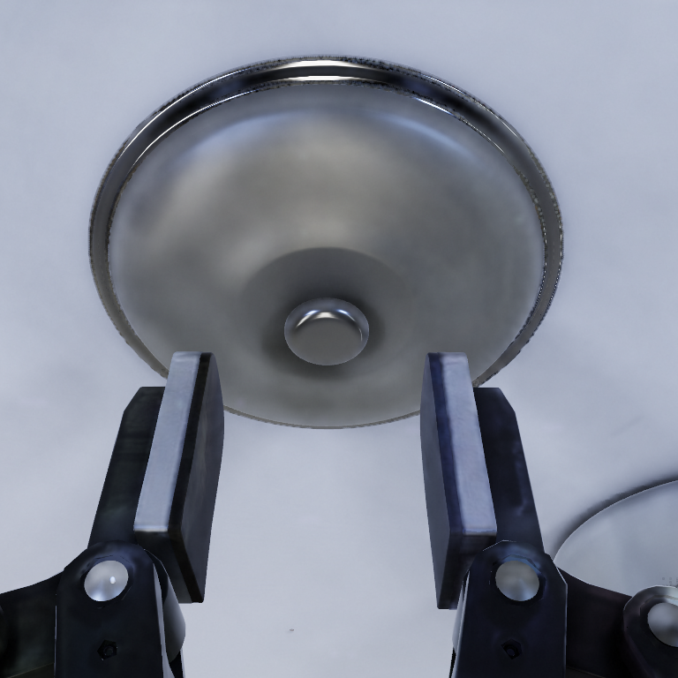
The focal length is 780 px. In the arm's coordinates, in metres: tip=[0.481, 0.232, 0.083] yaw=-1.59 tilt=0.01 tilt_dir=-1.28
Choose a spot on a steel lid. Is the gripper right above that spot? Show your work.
Steel lid: at (303, 305)
Spot straight below the gripper: (321, 339)
Gap right in the picture ≈ -0.003 m
Gap up in the picture ≈ 0.006 m
Picture right, in the arm's axes = (cos(yaw), sin(yaw)) = (cos(-1.59), sin(-1.59)) = (-0.019, -1.000)
Picture up, in the arm's axes = (-sin(yaw), cos(yaw)) = (1.000, -0.019)
Move = gap right × picture right + gap up × picture up = -0.003 × (-0.019, -1.000) + 0.006 × (1.000, -0.019) = (0.006, 0.003) m
Target = tip + move = (0.481, 0.232) + (0.006, 0.003) = (0.487, 0.235) m
Distance to move = √(0.006² + 0.003²) = 0.007 m
Lined up (within 0.02 m)? 0.007 < 0.02, so yes
